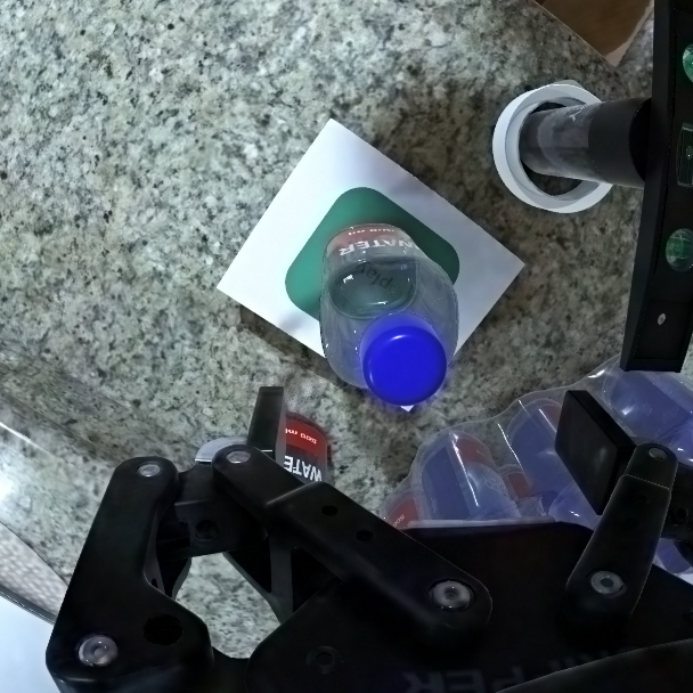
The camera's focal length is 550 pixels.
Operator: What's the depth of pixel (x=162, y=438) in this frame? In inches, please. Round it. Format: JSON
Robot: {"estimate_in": 18}
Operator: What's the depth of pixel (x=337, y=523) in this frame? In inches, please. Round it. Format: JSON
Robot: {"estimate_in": 3}
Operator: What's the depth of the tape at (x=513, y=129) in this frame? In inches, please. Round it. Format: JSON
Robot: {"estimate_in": 14}
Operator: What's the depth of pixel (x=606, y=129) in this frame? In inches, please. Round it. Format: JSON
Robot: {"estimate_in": 10}
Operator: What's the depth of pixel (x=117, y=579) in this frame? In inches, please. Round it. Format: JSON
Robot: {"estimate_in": 3}
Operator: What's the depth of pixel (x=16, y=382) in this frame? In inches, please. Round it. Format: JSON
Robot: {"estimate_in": 15}
